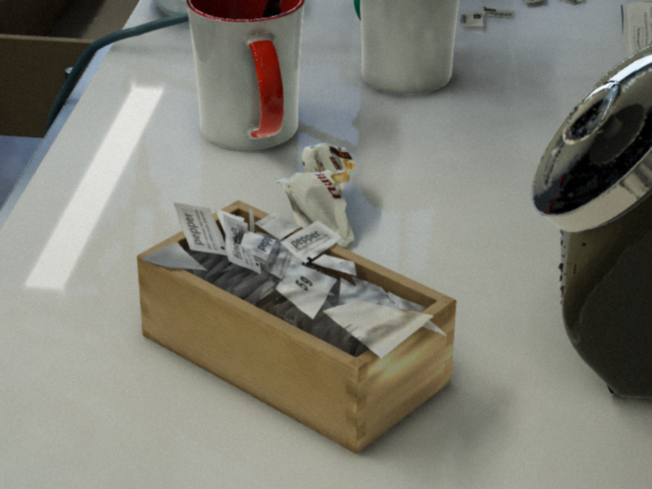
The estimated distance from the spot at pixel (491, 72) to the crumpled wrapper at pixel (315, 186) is 12.0 in.
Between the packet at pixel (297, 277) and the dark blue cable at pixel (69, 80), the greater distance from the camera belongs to the dark blue cable.
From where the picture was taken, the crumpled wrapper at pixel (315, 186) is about 39.4 in away.
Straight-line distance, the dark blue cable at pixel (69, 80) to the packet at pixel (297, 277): 20.6 in.
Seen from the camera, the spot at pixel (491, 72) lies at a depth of 49.0 in.
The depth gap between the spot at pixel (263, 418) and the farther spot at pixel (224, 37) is 8.8 in.
